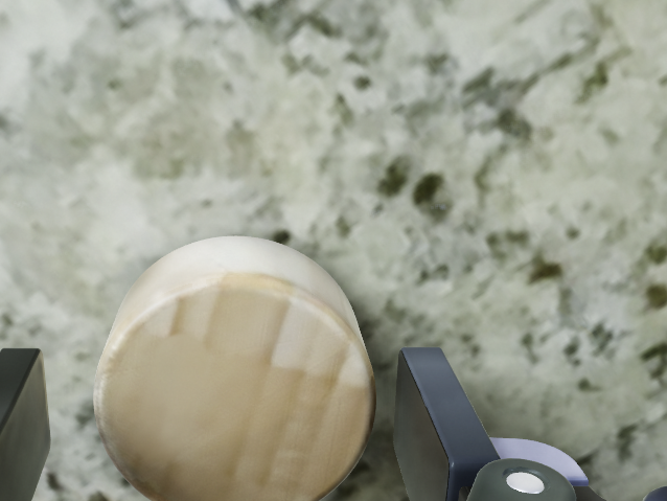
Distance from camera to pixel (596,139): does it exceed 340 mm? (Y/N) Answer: N.
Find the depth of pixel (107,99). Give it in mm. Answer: 140
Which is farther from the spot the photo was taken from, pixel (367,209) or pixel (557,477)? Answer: pixel (367,209)
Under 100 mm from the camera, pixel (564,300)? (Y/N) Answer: N.
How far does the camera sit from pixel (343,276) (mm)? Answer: 155
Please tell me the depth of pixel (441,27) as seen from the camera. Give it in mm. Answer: 142
